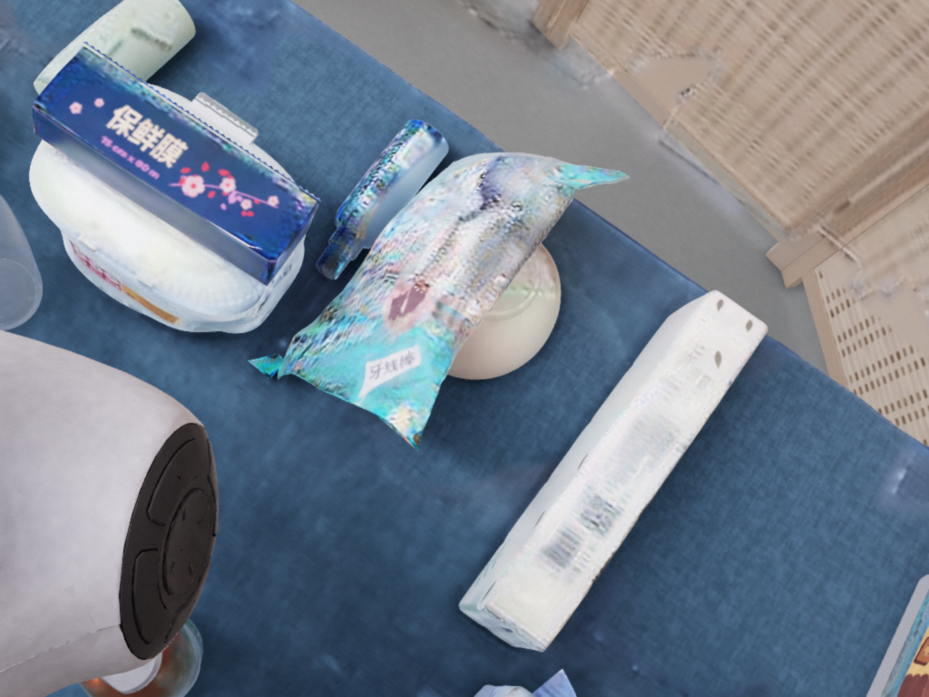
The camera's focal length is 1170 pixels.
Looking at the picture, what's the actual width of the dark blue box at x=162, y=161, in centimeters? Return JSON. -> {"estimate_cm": 5.9}
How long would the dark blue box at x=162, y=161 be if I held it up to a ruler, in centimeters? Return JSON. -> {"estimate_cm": 16.4}
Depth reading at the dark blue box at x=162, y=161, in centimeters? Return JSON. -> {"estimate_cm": 64.9}
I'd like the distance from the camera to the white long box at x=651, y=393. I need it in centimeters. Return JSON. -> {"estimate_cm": 76.2}
